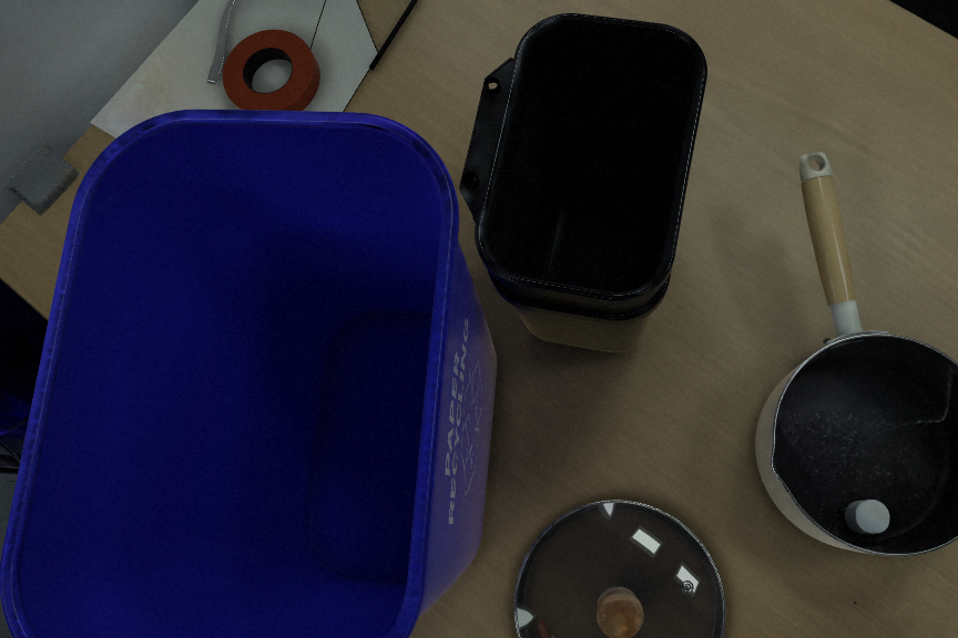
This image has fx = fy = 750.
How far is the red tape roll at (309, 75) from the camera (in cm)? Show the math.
Actual size: about 9.4 cm
Opposite edges: (223, 70), (319, 70)
Size in the image = 319 - 223 = 96 px
Depth = focal length * actual size / size in the image = 750 * 9.4 / 96 = 73.4 cm
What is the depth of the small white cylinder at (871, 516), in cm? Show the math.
Actual size: about 3.4 cm
Opposite edges: (844, 516), (888, 516)
Size in the image = 888 - 844 = 44 px
Depth = focal length * actual size / size in the image = 750 * 3.4 / 44 = 58.0 cm
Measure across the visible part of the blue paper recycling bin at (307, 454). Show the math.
Actual size: about 27.5 cm
Opposite edges: (35, 386), (491, 427)
Size in the image = sqrt((491 - 35)^2 + (427 - 386)^2) = 458 px
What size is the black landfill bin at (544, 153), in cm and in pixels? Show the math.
Actual size: about 19.7 cm
Opposite edges: (552, 302), (604, 16)
Size in the image = sqrt((604 - 552)^2 + (302 - 16)^2) = 291 px
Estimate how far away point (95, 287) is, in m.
0.396
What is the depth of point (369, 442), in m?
0.656
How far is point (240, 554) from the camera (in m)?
0.535
